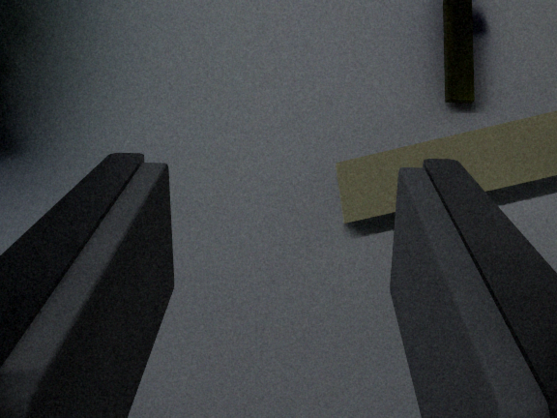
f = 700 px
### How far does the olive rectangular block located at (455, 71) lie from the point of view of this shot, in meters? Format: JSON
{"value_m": 0.234}

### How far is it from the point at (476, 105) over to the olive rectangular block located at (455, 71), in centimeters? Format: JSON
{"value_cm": 1.5}

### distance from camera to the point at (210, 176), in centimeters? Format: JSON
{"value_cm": 24.3}

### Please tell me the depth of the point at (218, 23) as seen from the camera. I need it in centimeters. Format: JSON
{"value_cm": 24.5}

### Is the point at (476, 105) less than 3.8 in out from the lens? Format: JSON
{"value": false}

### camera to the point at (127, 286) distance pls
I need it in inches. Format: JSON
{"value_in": 2.6}

